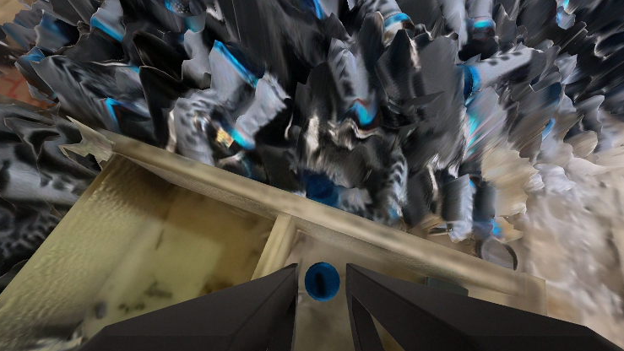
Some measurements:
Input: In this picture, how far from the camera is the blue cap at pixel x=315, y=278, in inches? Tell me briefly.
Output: The blue cap at pixel x=315, y=278 appears at a camera distance of 3.6 in.
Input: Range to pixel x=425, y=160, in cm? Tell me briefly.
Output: The distance between the lens and pixel x=425, y=160 is 9.5 cm.
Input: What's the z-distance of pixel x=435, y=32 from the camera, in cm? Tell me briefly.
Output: From the lens, pixel x=435, y=32 is about 8.9 cm away.
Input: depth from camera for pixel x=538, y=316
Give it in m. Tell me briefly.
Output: The range from the camera to pixel x=538, y=316 is 0.032 m.
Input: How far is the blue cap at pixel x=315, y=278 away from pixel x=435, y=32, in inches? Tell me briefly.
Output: The distance of the blue cap at pixel x=315, y=278 from pixel x=435, y=32 is about 4.6 in.
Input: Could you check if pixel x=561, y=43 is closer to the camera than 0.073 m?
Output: no
